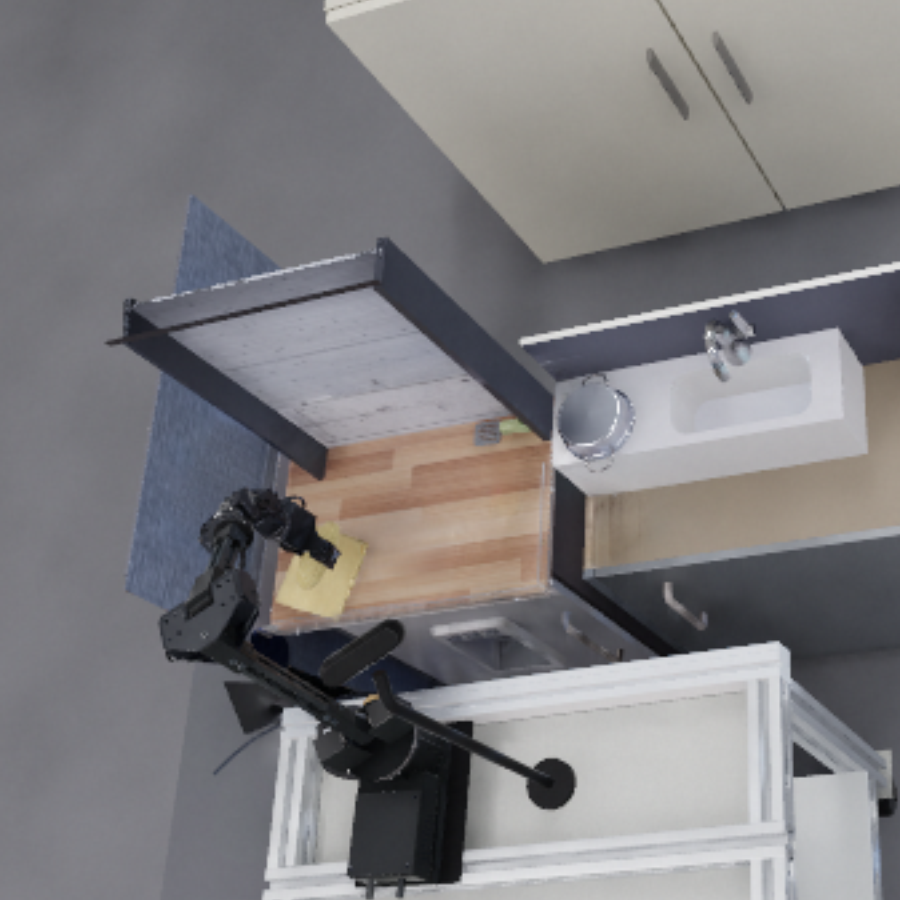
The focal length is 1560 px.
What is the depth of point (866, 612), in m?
2.108
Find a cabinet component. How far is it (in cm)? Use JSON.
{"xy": [871, 583], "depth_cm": 200.5}
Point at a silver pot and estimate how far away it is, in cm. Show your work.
Pixel: (602, 409)
Opposite edges: (569, 450), (624, 395)
Apparent size = √((624 − 569)² + (450 − 395)²) = 78 px
Actual size ≈ 9.6 cm
Depth = focal length × actual size ÷ apparent size = 1560 × 9.6 ÷ 78 = 192.0 cm
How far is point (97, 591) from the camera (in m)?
2.891
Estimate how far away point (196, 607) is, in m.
1.576
